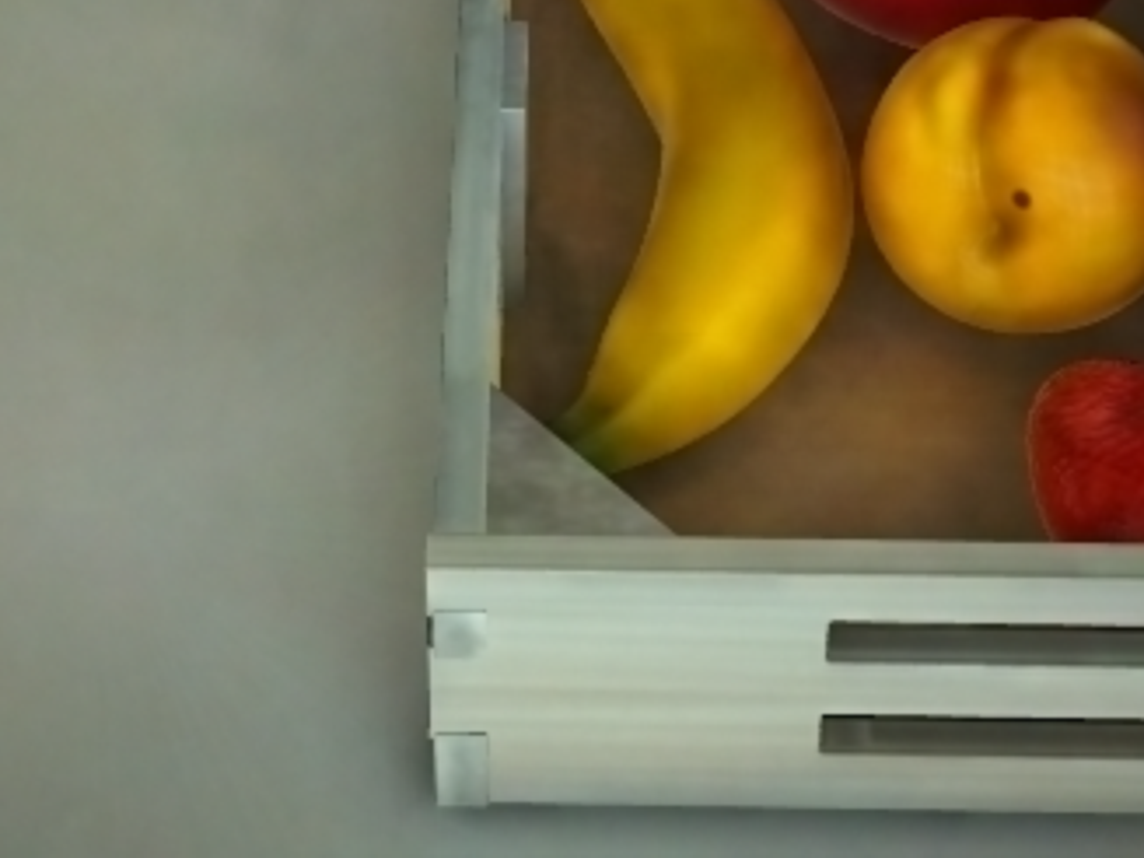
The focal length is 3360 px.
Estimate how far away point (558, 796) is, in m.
0.560
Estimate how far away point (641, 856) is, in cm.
55.3
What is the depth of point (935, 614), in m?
0.533
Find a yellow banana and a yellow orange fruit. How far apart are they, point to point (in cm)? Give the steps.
Yellow banana: pixel (715, 337), depth ~ 60.8 cm
Yellow orange fruit: pixel (1093, 201), depth ~ 61.5 cm
Difference across the image ~ 7.4 cm
Depth difference = 61.5 - 60.8 = 0.7 cm
Straight-line distance = sqrt(difference across the image**2 + depth difference**2) = sqrt(7.4**2 + 0.7**2) = 7.4 cm
